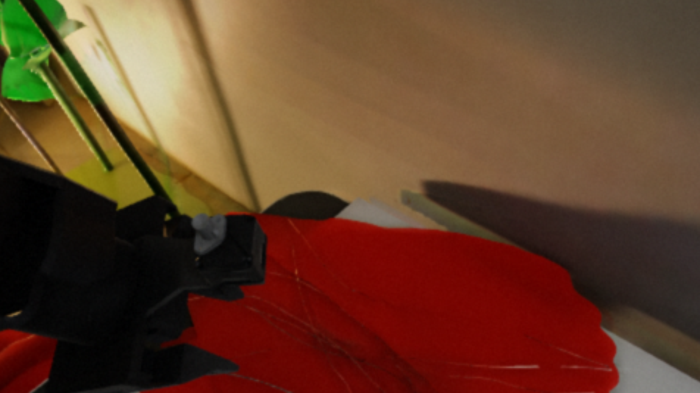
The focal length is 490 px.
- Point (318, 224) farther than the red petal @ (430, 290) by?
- 7.0 cm.
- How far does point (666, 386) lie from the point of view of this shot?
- 36.0 cm.
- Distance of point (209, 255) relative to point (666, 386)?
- 35.2 cm.
